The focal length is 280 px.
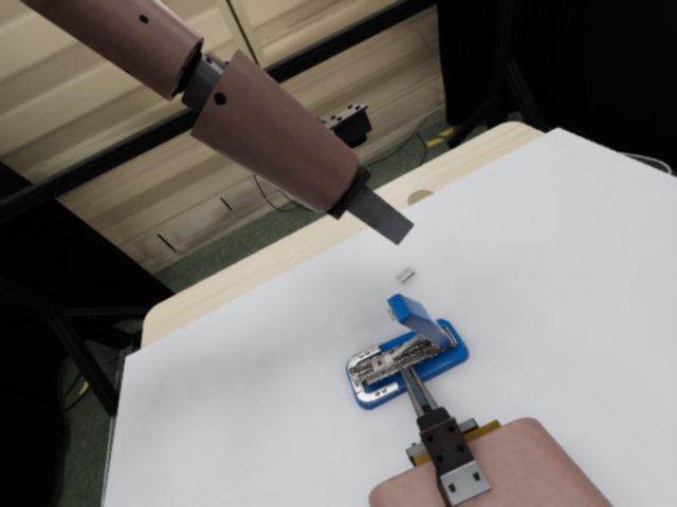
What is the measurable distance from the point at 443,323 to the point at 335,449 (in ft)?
0.58

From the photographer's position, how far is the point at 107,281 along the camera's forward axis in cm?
118.9

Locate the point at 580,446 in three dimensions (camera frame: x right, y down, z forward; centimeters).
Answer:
(20.7, 16.5, 24.3)

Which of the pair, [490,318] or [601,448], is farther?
[490,318]

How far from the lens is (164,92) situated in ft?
0.55

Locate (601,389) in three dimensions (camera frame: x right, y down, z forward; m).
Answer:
(0.241, 0.125, 0.261)

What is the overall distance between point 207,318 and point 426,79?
162.4 cm

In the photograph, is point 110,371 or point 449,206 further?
point 110,371

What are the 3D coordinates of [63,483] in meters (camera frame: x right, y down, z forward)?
(-1.019, 0.854, 1.056)

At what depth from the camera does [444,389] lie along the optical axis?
299mm

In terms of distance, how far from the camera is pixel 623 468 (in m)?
0.23

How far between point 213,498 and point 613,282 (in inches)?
19.31

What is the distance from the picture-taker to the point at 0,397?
1.06m

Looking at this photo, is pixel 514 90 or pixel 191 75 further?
pixel 514 90

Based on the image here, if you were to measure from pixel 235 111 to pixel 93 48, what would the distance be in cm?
9.8

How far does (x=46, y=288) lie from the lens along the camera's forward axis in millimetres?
1134

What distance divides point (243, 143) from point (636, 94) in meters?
1.49

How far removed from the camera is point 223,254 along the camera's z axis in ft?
5.17

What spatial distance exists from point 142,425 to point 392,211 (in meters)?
0.43

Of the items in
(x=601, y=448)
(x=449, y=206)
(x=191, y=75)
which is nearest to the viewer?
(x=191, y=75)

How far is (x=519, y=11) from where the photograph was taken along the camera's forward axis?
100.1cm

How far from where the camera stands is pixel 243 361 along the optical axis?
0.39 metres

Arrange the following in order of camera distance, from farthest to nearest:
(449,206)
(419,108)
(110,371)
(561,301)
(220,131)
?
(419,108) > (110,371) > (449,206) > (561,301) > (220,131)
